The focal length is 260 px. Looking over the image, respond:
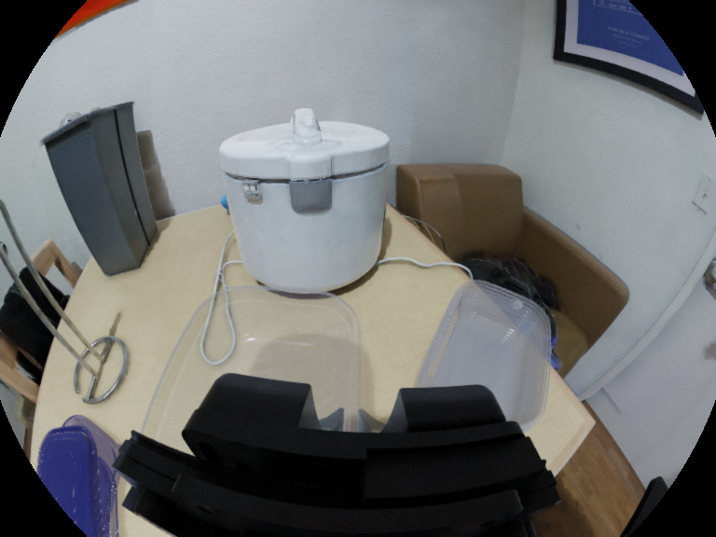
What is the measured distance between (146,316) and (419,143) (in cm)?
95.6

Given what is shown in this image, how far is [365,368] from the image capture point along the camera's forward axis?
331mm

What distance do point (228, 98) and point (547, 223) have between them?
49.37 inches

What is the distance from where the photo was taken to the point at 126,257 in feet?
1.371

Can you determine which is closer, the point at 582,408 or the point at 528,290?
the point at 582,408

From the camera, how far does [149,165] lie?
0.532 meters

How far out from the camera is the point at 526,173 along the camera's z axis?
38.54 inches

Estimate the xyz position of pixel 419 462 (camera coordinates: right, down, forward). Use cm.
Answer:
(0.9, 2.9, 3.1)

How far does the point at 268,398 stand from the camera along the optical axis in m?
0.041

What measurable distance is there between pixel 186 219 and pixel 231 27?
0.541 m

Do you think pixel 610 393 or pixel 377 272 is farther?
pixel 610 393

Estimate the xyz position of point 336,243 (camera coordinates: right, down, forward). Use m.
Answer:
(-0.029, -0.033, 0.351)

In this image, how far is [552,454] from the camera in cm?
21.5

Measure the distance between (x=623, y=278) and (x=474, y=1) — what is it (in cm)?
117.6

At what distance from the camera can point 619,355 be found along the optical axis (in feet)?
2.144

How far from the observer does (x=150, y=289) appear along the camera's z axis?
40.9 centimetres

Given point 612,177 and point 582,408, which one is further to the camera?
point 612,177
